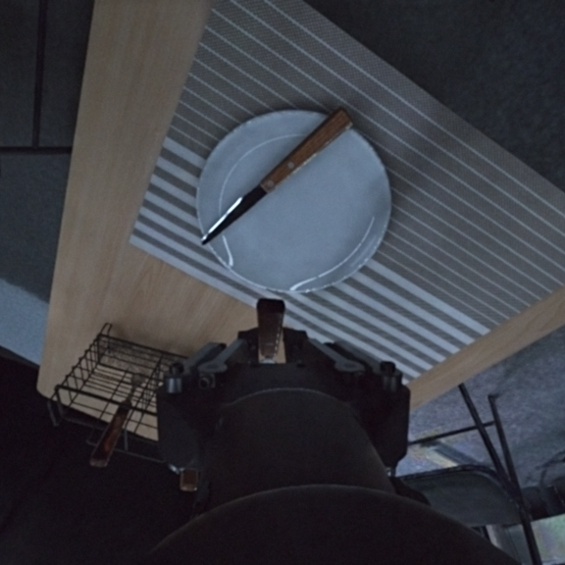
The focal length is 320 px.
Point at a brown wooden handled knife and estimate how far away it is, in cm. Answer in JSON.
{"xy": [299, 154], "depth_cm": 29.3}
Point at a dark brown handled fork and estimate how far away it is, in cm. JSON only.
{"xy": [265, 307], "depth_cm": 19.3}
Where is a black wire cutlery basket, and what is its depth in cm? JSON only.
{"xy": [148, 439], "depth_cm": 46.7}
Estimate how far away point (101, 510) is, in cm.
124.1
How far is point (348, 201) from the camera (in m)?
0.334
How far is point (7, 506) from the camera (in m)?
1.125
